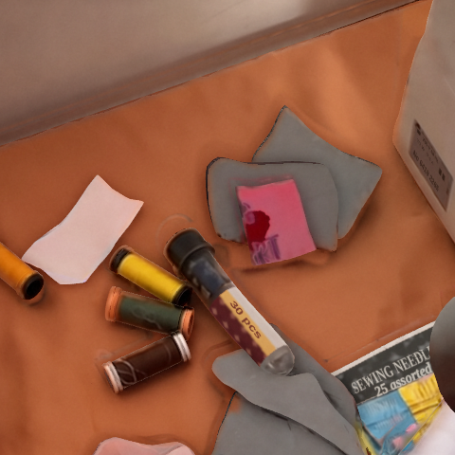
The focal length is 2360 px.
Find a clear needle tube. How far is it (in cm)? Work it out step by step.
Location: (203, 263)
Opposite edges: (223, 328), (251, 305)
Span in pixels = √((251 − 223)² + (328 − 305)²) = 36 px
Actual span ≈ 2.5 cm
Distance from the camera = focal length × actual span ÷ span in pixels = 2360 × 2.5 ÷ 36 = 163.9 cm
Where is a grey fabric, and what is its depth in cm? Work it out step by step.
Location: (263, 221)
Opposite edges: (209, 211), (338, 211)
Span in pixels = 338 − 209 = 129 px
Actual span ≈ 9.1 cm
Distance from the camera = focal length × actual span ÷ span in pixels = 2360 × 9.1 ÷ 129 = 166.5 cm
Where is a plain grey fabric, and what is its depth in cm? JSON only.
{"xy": [361, 173], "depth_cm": 169.1}
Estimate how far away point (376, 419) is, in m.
1.606
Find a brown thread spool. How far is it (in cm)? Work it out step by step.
Location: (173, 346)
Opposite edges: (107, 379), (186, 343)
Span in pixels = √((186 − 107)² + (379 − 343)²) = 87 px
Actual span ≈ 6.0 cm
Distance from the camera = focal length × actual span ÷ span in pixels = 2360 × 6.0 ÷ 87 = 162.8 cm
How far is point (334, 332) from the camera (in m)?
1.643
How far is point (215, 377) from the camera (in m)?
1.624
